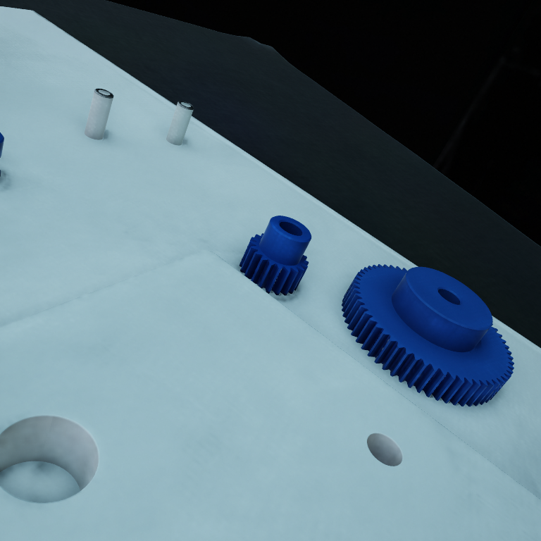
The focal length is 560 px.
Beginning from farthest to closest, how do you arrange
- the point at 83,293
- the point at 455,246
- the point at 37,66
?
the point at 455,246
the point at 37,66
the point at 83,293

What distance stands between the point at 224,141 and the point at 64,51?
10.3cm

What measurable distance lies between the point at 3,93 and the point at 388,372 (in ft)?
0.623

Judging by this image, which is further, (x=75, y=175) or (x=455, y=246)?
(x=455, y=246)

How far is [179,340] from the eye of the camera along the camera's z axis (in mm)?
132

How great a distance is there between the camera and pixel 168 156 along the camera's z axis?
24.7cm

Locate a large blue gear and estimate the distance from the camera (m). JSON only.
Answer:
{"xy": [440, 316], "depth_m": 0.180}

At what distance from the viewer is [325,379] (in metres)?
0.142

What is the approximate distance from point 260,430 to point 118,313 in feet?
0.140

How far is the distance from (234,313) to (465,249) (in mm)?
207

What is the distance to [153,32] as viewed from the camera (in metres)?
0.431

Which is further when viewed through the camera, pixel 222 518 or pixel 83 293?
pixel 83 293

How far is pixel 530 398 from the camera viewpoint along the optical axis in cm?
20.1

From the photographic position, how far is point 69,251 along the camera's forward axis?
165 mm

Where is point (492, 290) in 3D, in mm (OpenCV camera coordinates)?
(112, 10, 284)

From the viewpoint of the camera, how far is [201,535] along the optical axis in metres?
0.095

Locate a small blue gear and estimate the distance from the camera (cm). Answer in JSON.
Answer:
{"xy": [277, 273], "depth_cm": 18.5}

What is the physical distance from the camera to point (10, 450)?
0.103 metres

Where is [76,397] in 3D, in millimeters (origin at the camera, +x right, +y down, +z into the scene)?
(-37, 24, 108)
